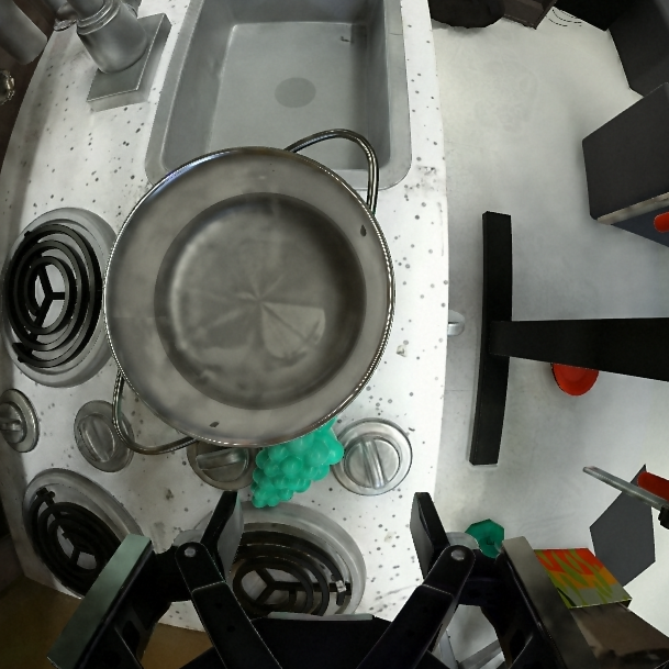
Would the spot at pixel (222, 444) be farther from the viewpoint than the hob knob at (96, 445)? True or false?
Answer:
false
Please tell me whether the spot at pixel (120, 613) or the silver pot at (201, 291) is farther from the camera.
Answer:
the silver pot at (201, 291)
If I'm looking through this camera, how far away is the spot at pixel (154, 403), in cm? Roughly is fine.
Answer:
15 cm
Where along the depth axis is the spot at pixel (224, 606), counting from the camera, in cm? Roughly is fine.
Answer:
8 cm
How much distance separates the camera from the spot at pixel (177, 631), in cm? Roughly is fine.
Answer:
22 cm
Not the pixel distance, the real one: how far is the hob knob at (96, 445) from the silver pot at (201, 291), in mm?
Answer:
130 mm
